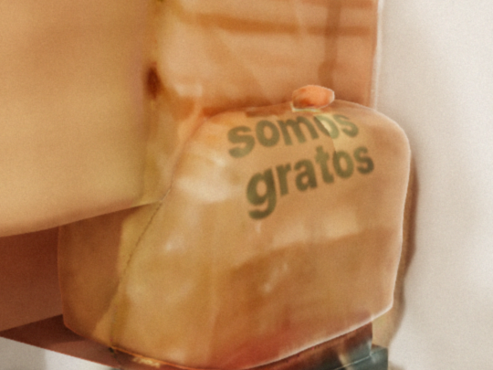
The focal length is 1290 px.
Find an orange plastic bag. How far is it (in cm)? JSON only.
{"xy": [264, 230], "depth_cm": 82.0}
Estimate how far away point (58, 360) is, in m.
0.888
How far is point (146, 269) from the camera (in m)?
0.846
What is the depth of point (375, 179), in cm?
88.8
